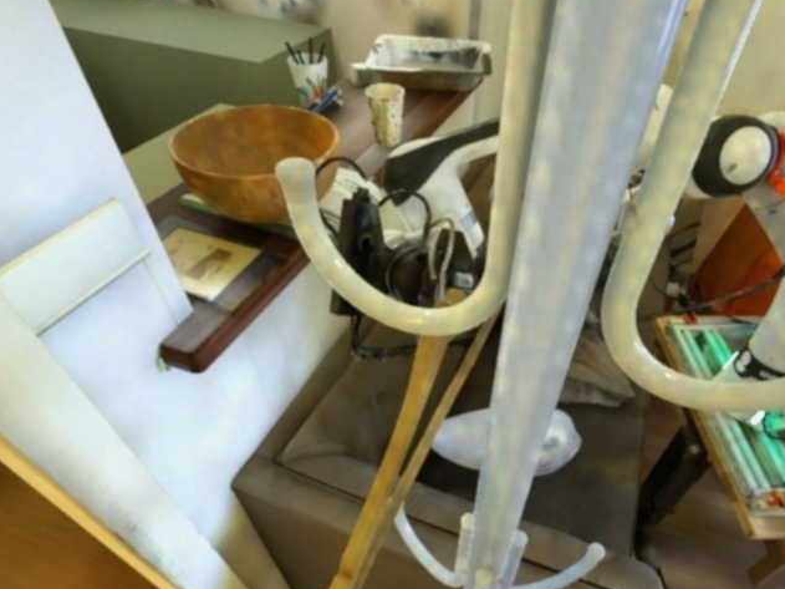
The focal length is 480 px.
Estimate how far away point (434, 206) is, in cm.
64.6
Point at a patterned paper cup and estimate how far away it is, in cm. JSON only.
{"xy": [383, 121], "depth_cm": 108.9}
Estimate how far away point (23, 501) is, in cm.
159.9
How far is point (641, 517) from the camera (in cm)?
145.4
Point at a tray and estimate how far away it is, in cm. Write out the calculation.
Position in the image: (457, 72)
Endpoints: (367, 59), (491, 67)
Span in the image = √((491 - 367)² + (67 - 59)²) = 124 px
Actual span ≈ 35.4 cm
Distance from the camera = focal length × actual span / span in the image = 480 × 35.4 / 124 = 137.0 cm
